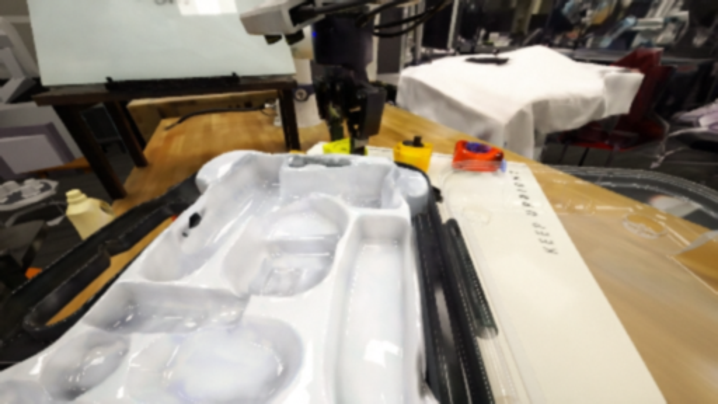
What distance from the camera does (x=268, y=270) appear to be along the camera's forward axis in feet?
0.590

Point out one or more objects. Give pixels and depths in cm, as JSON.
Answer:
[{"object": "dark brown stand", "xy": [70, 107], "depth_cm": 41.9}]

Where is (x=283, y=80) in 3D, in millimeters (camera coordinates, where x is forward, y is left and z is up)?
(496, 144, 233)

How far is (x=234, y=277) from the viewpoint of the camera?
0.157 metres

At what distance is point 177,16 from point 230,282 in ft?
1.891

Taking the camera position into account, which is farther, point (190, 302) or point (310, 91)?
point (310, 91)

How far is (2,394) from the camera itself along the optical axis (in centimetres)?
10.4

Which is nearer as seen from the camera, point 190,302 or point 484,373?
point 484,373

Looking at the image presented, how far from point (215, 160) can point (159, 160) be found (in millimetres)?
576

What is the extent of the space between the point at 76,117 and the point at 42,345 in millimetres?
484

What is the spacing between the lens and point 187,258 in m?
0.183

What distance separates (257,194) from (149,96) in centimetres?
34.9

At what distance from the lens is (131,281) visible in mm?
138

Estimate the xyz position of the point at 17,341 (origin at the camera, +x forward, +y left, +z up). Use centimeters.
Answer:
(12.7, 16.8, -6.9)

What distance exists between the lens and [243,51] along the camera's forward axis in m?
0.508

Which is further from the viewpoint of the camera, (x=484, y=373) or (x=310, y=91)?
(x=310, y=91)

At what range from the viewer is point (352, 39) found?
28.0 cm

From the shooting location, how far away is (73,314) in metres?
0.128
